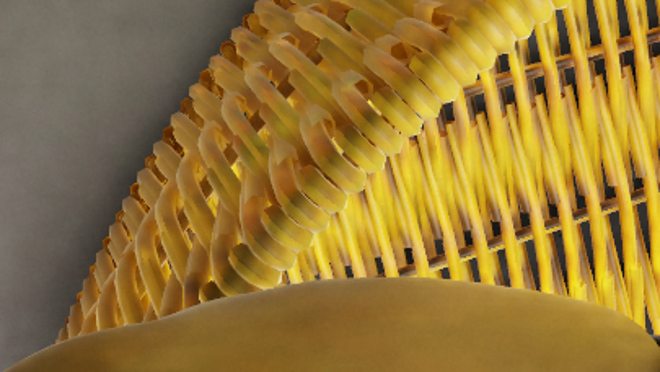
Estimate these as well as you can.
<question>I need to know: is the point at (x=238, y=142) over 10 inches from the camera?</question>
<answer>no</answer>
<question>I need to know: is the wicker basket at (x=316, y=204) over 8.6 inches from the camera?</question>
<answer>no</answer>
<question>I need to know: is the point at (x=523, y=332) over 5.5 inches from the camera?</question>
<answer>no</answer>
<question>I need to know: is the point at (x=636, y=283) over 8 inches from the camera?</question>
<answer>yes</answer>
